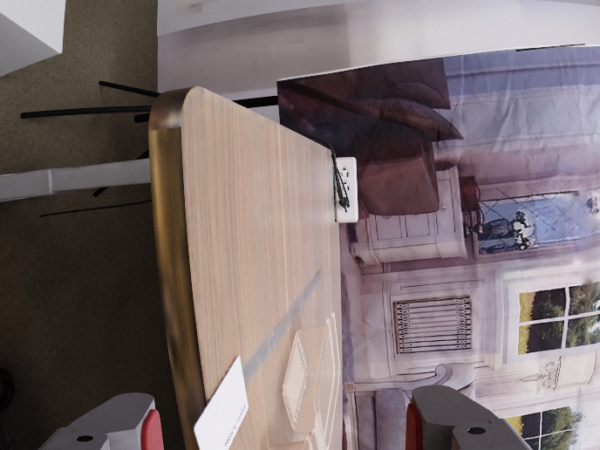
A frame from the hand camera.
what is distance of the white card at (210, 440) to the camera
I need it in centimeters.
The camera is separated from the white card at (210, 440) by 24.0 centimeters.
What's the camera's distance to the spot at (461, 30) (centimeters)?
In this image, the depth of the spot at (461, 30) is roughly 148.4 centimeters.
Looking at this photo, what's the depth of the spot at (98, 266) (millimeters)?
The spot at (98, 266) appears at a camera distance of 1339 millimeters.
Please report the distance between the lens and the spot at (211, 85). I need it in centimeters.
The estimated depth of the spot at (211, 85) from the camera is 168.8 centimeters.
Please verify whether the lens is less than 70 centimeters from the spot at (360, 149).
No.
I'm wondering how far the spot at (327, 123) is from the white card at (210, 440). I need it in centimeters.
From the white card at (210, 440) to the spot at (327, 123) it is 80.0 centimeters.
